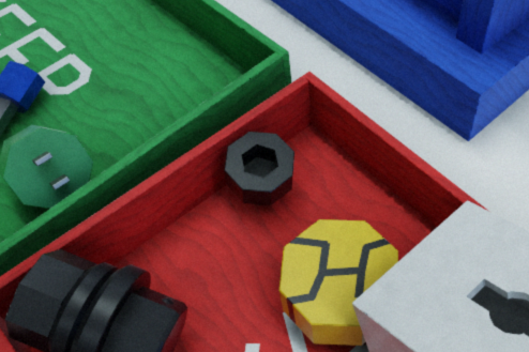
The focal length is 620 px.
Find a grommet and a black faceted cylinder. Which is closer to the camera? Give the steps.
Grommet: at (266, 162), depth ≈ 24.0 cm
Black faceted cylinder: at (131, 331), depth ≈ 18.3 cm
Comparison: 18.3 < 24.0
Answer: black faceted cylinder
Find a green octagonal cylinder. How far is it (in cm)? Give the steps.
Pixel: (44, 155)
Edge pixels: (9, 186), (78, 139)
Span in pixels = √((78 − 9)² + (186 − 139)²) = 83 px
Physical span ≈ 2.8 cm
Depth = focal length × physical span / span in pixels = 620 × 2.8 / 83 = 20.9 cm
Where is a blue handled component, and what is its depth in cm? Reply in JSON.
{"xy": [19, 96], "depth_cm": 26.1}
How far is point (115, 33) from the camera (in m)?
0.300
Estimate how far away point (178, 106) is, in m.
0.273
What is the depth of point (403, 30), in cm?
26.5
